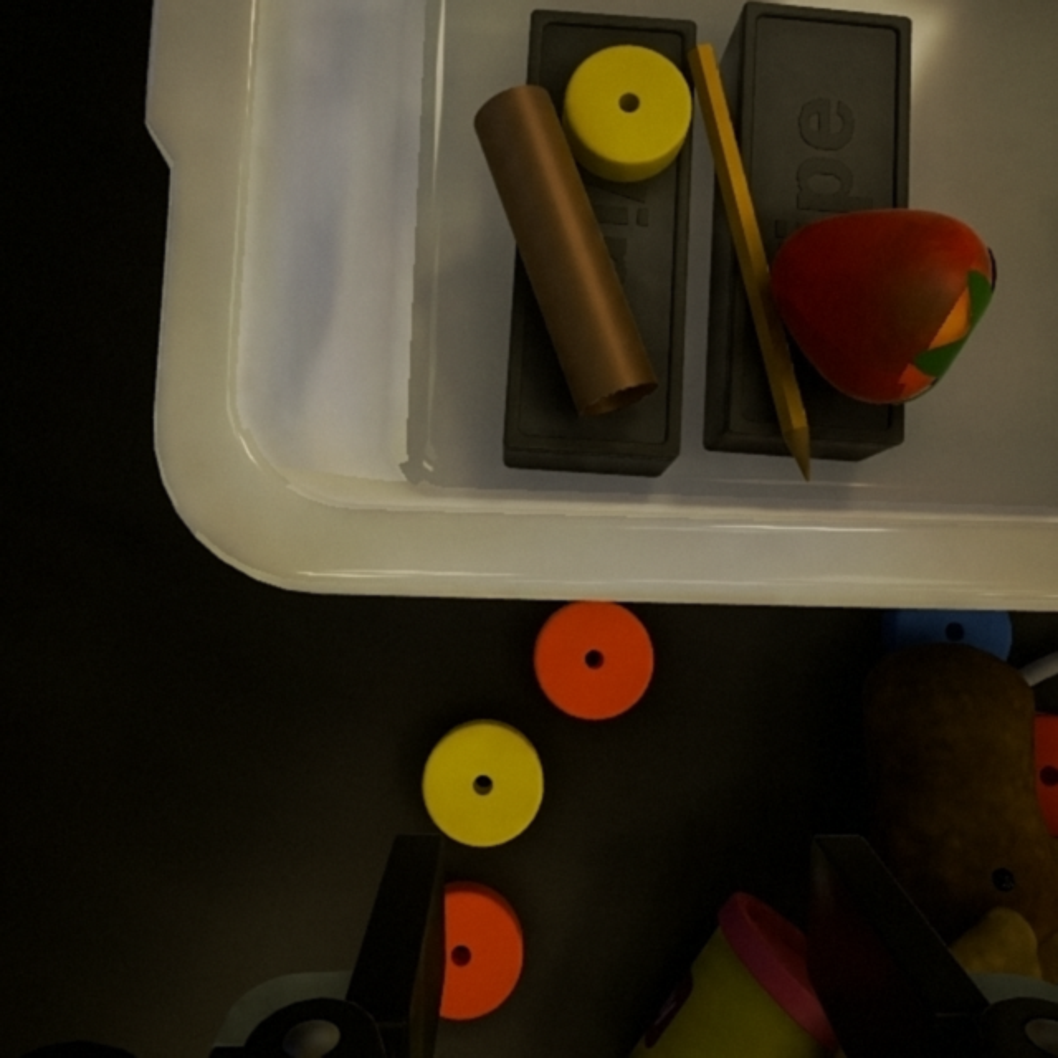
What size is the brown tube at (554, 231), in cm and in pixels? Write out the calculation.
True size ~ 8.5 cm
Edge pixels: (502, 91), (621, 408)
Size in the image = sqrt((621 - 502)**2 + (408 - 91)**2) = 339 px
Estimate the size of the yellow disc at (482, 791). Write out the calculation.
True size ~ 3.4 cm
Edge pixels: (482, 719), (482, 845)
Size in the image = 845 - 719 = 126 px
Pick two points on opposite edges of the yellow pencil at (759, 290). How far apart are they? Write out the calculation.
True size ~ 12.2 cm
Edge pixels: (698, 45), (807, 480)
Size in the image = sqrt((807 - 698)**2 + (480 - 45)**2) = 448 px
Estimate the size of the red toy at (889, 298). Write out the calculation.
True size ~ 5.0 cm
Edge pixels: (792, 233), (963, 348)
Size in the image = sqrt((963 - 792)**2 + (348 - 233)**2) = 206 px
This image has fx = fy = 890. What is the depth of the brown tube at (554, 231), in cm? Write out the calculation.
Depth = focal length * true size / size in the image = 890 * 8.5 / 339 = 22.3 cm
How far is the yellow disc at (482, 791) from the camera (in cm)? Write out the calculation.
Depth = focal length * true size / size in the image = 890 * 3.4 / 126 = 24.0 cm
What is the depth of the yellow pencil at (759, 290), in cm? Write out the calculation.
Depth = focal length * true size / size in the image = 890 * 12.2 / 448 = 24.2 cm
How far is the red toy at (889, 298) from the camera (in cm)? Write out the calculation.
Depth = focal length * true size / size in the image = 890 * 5.0 / 206 = 21.6 cm
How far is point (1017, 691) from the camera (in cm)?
22.6
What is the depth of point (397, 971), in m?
0.09
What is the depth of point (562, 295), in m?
0.22
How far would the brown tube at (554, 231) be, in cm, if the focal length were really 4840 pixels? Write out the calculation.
Depth = focal length * true size / size in the image = 4840 * 8.5 / 339 = 121.4 cm
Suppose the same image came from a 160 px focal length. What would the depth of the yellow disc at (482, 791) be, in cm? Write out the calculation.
Depth = focal length * true size / size in the image = 160 * 3.4 / 126 = 4.3 cm
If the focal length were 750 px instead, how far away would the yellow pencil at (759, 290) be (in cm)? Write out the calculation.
Depth = focal length * true size / size in the image = 750 * 12.2 / 448 = 20.4 cm
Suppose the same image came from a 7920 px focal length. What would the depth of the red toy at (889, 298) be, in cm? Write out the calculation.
Depth = focal length * true size / size in the image = 7920 * 5.0 / 206 = 192.2 cm
